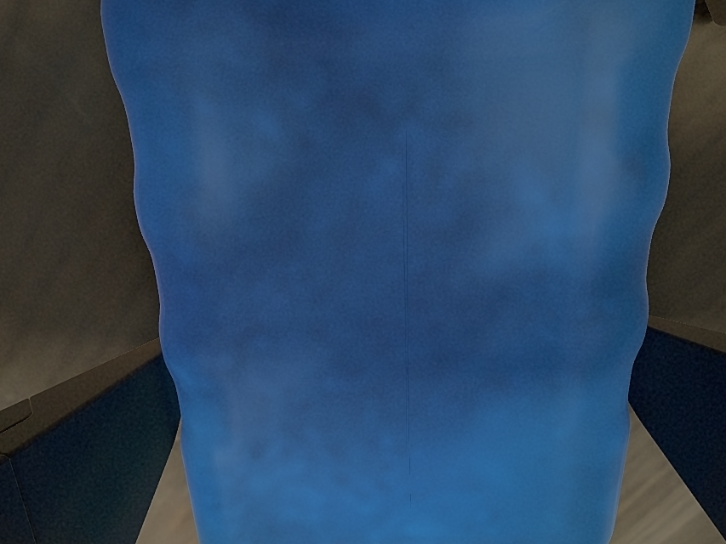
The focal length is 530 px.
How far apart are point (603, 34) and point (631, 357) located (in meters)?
0.053

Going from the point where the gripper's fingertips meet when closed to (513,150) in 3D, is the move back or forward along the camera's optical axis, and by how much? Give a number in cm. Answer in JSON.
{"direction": "back", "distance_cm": 3.2}

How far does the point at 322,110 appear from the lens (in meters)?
0.077

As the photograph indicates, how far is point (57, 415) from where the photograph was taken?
0.068m

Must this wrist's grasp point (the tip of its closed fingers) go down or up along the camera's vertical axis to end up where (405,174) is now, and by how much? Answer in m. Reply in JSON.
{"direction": "up", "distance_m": 0.031}

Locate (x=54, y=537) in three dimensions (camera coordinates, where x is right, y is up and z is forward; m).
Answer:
(-0.039, -0.033, 0.065)

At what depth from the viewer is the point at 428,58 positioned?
7.6 centimetres

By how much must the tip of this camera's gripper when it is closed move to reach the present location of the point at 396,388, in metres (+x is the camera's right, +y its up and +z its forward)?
(0.000, -0.004, -0.019)

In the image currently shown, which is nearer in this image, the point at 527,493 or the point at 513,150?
the point at 513,150

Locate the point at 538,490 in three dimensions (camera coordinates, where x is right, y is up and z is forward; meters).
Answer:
(0.033, -0.042, 0.102)

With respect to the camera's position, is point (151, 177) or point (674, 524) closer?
point (151, 177)

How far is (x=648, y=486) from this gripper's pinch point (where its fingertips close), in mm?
81

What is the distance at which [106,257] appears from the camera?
11.0 cm

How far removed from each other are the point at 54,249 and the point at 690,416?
12.3 cm

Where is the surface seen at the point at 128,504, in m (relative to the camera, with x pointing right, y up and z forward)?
(-0.037, -0.037, 0.083)

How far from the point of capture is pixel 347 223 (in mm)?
83

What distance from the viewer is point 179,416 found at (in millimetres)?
102

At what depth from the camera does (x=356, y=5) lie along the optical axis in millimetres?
72

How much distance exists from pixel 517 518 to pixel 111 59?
4.21 inches

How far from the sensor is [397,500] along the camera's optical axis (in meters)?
0.102

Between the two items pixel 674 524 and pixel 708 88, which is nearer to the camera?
pixel 708 88

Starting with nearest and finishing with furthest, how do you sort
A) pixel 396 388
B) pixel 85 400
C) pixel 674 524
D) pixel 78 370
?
pixel 85 400 < pixel 396 388 < pixel 78 370 < pixel 674 524

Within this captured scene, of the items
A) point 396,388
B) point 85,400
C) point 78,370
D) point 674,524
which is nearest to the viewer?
point 85,400

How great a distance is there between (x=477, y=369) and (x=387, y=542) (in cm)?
4.2

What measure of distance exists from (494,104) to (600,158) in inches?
0.72

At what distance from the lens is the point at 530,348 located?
0.092 metres
